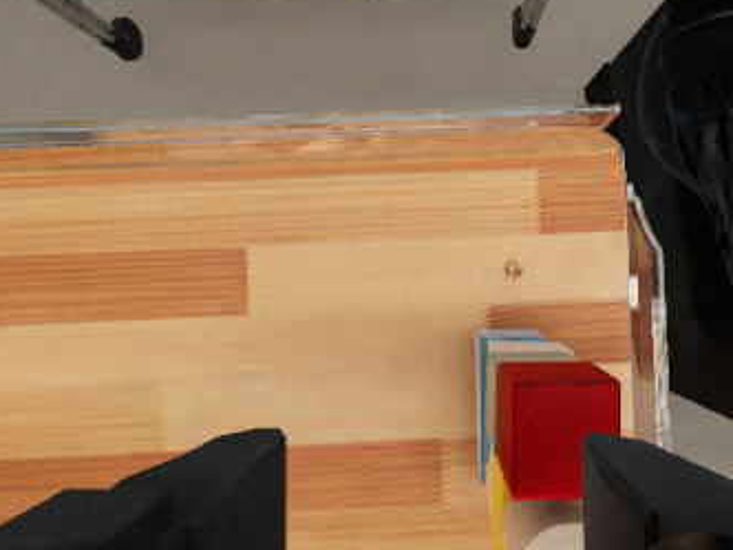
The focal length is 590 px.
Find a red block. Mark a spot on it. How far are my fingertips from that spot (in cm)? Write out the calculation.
Where the fingertips would meet: pixel (434, 495), depth ~ 10.5 cm
Red block: pixel (581, 396), depth ~ 15.1 cm
Ahead = object depth - fingertip depth = 15.1 - 10.5 = 4.6 cm
Right of the fingertips ~ 3.7 cm
Down from the fingertips ~ -0.8 cm
Straight-line distance = sqrt(ahead**2 + right**2 + down**2) = sqrt(4.6**2 + 3.7**2 + (-0.8)**2) = 6.0 cm
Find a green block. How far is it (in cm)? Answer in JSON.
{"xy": [495, 405], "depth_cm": 18.0}
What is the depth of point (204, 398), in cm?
26.4
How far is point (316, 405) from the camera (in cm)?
26.5
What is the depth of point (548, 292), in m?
0.267
